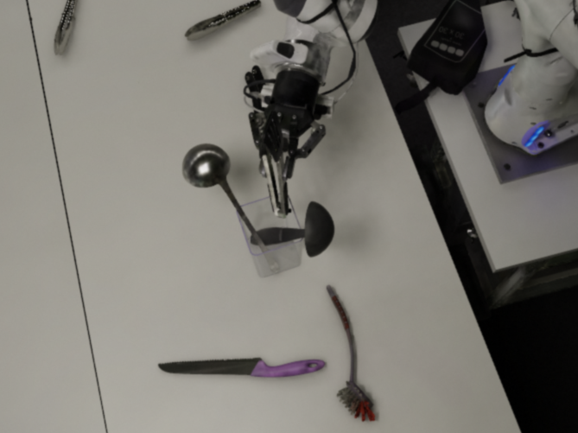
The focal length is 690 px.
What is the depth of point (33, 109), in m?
1.59
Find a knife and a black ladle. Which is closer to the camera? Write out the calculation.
Knife: pixel (260, 365), depth ≈ 134.3 cm
Black ladle: pixel (315, 241), depth ≈ 115.1 cm
Compare the depths: 115.1 < 134.3
Closer: black ladle
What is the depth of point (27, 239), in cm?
147.8
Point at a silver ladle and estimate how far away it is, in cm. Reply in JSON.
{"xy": [202, 165], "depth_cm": 121.9}
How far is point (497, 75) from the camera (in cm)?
151.7
